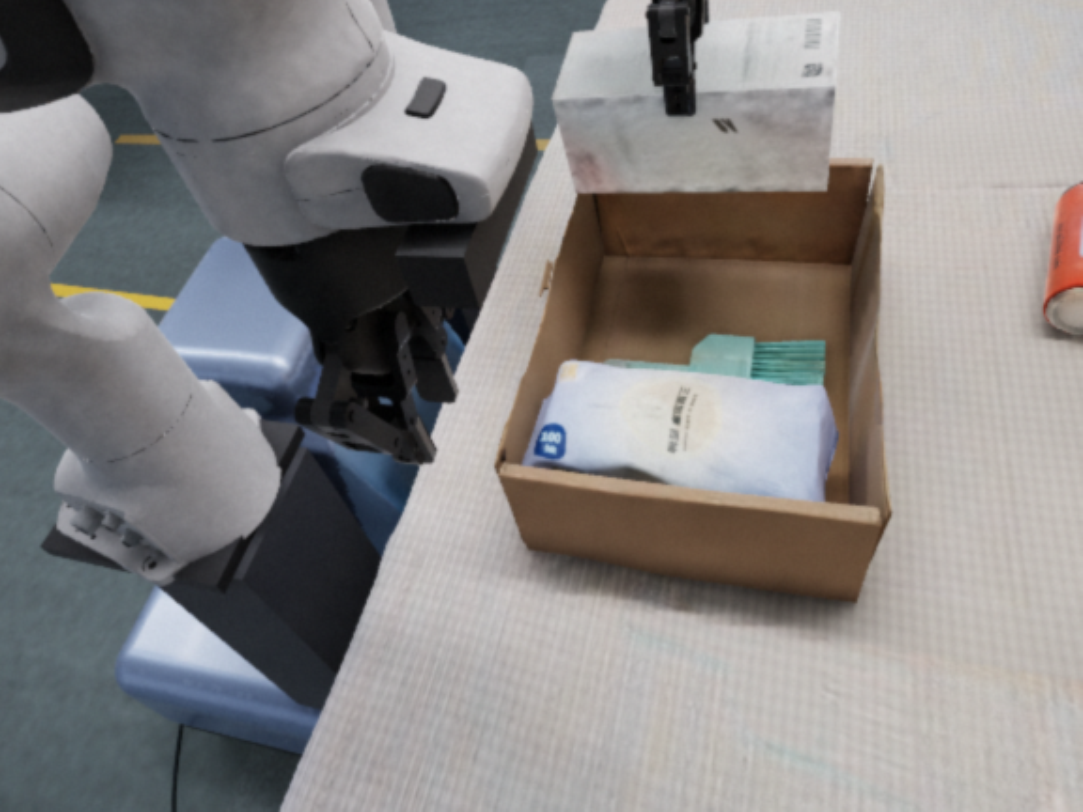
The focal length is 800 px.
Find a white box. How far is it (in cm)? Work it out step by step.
Pixel: (771, 96)
Endpoints: (552, 104), (834, 101)
Size in pixels = √((834 - 552)² + (104 - 101)²) = 282 px
True size ≈ 20.1 cm
Distance from the camera = focal length · true size / size in pixels = 800 · 20.1 / 282 = 57.0 cm
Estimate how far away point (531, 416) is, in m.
0.649
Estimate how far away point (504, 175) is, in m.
0.268
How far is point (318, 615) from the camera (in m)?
0.830
